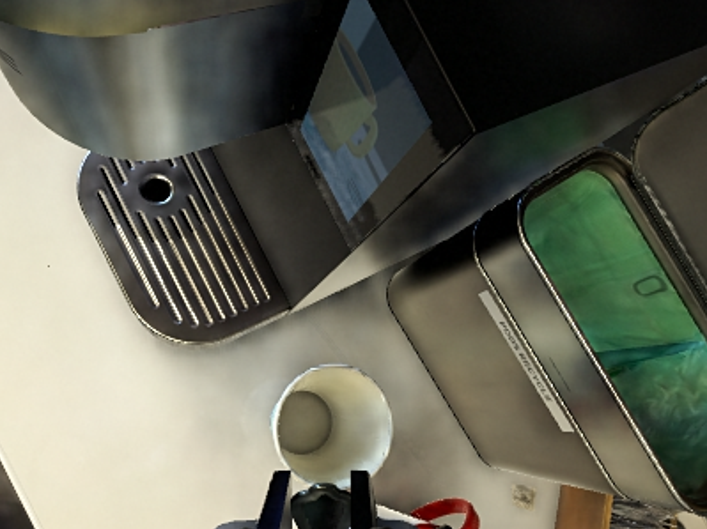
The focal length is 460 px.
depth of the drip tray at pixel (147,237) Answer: Around 38.6 cm.
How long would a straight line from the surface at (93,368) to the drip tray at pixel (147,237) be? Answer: Around 12.1 cm.
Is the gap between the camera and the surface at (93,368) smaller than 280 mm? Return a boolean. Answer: False
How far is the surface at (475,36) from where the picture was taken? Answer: Around 16.1 cm.
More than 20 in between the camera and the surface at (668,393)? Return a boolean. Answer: False
